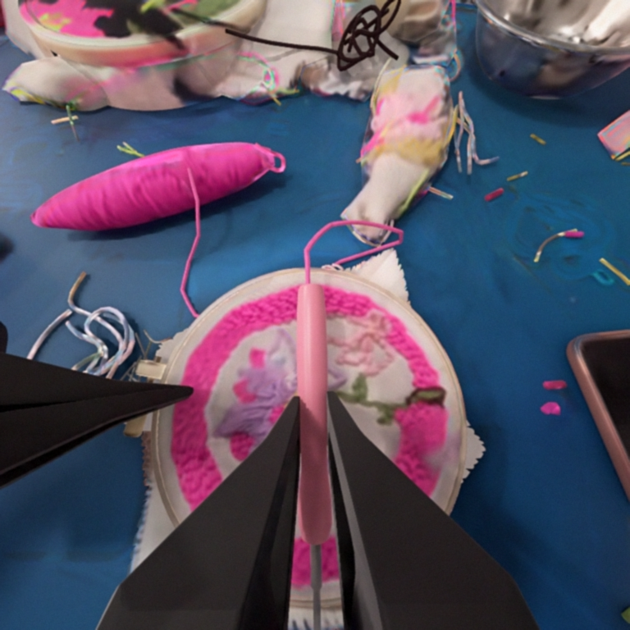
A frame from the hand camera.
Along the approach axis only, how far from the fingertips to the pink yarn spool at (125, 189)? 4.3in
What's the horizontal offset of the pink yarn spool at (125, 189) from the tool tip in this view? left: 4.9in
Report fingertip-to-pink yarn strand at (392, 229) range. 4.1in
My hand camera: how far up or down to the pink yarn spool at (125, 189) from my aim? up: 3.3in
